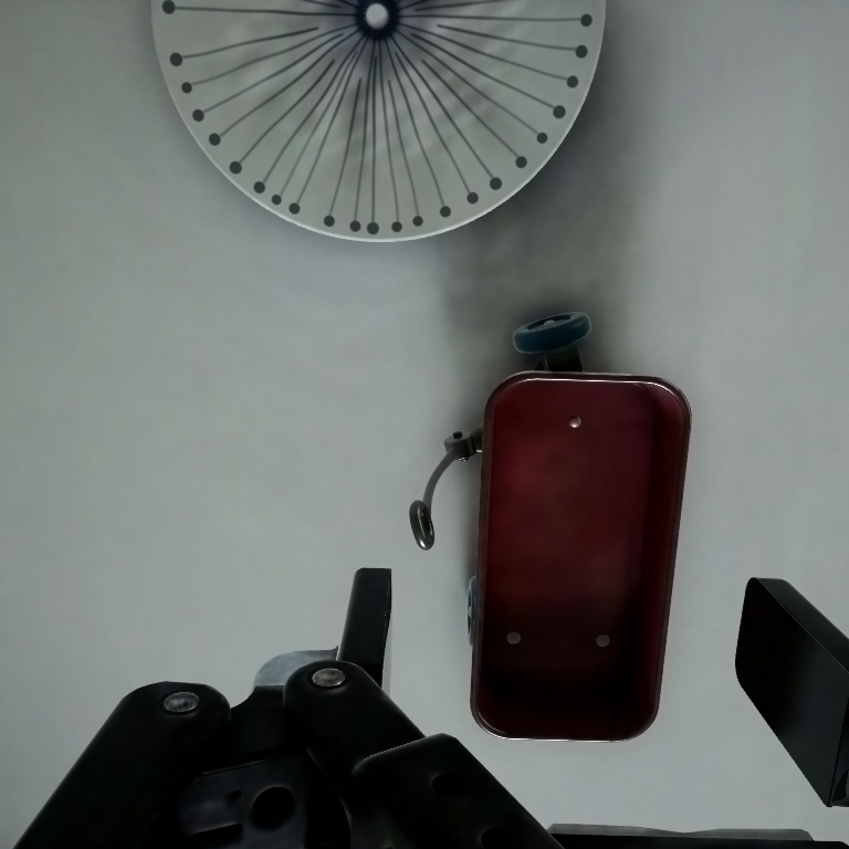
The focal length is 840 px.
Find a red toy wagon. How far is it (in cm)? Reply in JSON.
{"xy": [577, 570], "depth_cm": 23.0}
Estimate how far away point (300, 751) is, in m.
0.107
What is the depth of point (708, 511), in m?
0.252
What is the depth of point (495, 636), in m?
0.235
